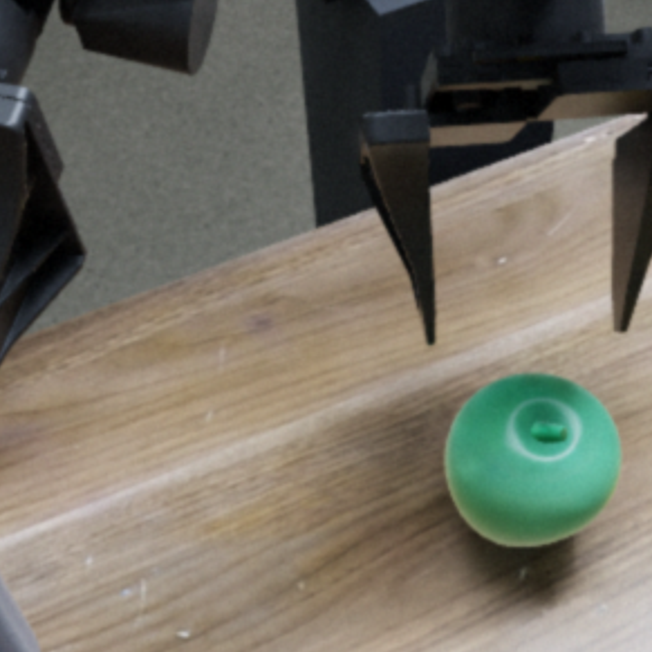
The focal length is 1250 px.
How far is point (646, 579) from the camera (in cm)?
52.5
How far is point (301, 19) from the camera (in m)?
0.911
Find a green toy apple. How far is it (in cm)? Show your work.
Position in the image: (525, 433)
Endpoints: (533, 371), (533, 546)
Apparent size = 546 − 371 = 175 px
Real size ≈ 7.0 cm
Depth = focal length × real size / apparent size = 1250 × 7.0 / 175 = 50.0 cm
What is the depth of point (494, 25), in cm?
42.7
